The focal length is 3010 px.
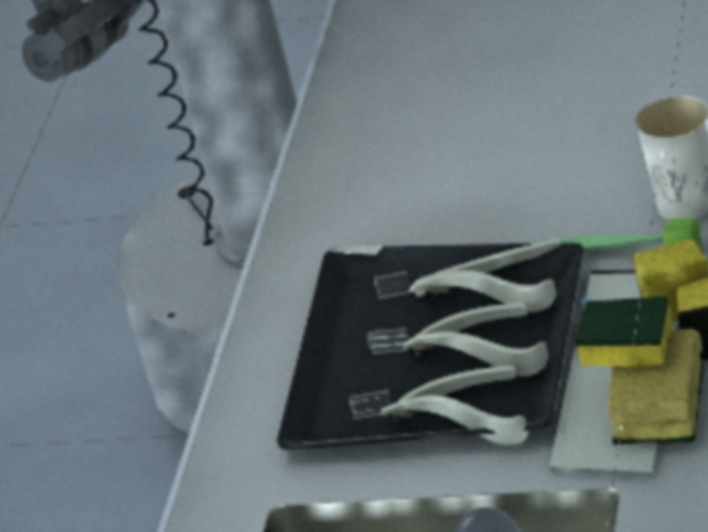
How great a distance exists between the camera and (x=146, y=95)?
5.573 m

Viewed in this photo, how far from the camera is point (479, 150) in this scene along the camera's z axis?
3.663m

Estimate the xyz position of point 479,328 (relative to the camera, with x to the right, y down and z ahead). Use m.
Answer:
(0.141, 0.070, 3.360)

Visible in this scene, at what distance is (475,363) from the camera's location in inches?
130.27

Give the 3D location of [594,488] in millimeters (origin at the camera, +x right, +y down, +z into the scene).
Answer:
(248, 229, 3098)

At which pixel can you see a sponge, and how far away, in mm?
(682, 434), 3116 mm

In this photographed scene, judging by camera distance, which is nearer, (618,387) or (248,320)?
(618,387)

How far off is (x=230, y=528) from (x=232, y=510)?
0.030m

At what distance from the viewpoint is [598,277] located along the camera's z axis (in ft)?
11.108

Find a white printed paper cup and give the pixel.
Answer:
(684, 136)

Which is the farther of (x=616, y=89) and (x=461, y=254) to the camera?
(x=616, y=89)

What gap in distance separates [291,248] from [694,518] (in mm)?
742

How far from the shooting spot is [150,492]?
4598mm

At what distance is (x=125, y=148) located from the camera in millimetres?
5435

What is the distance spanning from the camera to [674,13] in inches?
150.79

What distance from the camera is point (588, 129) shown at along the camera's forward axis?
143.72 inches

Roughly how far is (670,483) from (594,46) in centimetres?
88.4

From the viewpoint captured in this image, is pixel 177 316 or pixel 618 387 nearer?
pixel 618 387

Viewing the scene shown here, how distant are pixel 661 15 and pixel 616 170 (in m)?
0.347
